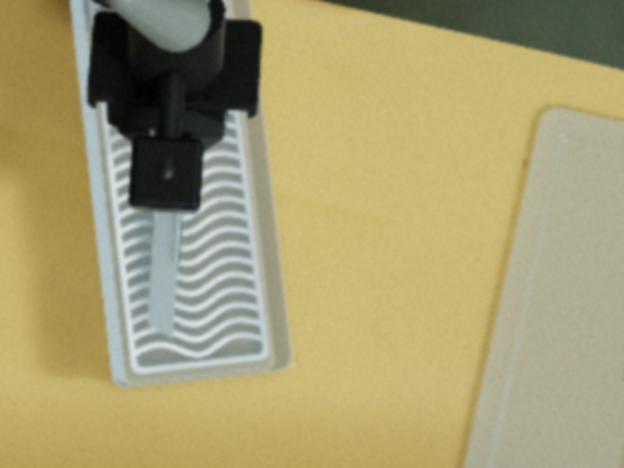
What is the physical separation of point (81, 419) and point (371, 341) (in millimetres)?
188

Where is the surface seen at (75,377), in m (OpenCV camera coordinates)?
(-0.148, 0.089, 2.104)

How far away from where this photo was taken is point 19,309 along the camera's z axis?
210.8 centimetres

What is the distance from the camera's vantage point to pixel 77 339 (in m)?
2.107

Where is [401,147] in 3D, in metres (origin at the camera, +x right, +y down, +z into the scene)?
(0.056, -0.055, 2.136)

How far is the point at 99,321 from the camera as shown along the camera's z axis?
6.921 ft

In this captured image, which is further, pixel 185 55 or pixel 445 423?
pixel 445 423

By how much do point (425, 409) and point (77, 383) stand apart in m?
0.218

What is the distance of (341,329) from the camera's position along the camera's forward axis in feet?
6.946

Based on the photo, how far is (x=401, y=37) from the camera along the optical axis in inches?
84.47

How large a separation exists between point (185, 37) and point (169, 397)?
0.868 ft

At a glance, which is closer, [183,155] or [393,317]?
[183,155]

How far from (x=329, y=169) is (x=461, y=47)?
11.5cm

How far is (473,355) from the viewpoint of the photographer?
6.952 ft

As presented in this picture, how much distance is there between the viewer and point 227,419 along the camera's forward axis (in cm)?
210.5

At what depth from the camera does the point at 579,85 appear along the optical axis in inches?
84.53

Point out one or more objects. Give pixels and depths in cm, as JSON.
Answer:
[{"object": "white wavy ribbed panel", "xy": [129, 317], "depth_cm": 210.1}, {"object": "silver box cutter", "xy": [169, 265], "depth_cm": 208.8}, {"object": "clear plastic tray lid", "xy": [589, 243], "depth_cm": 212.9}]
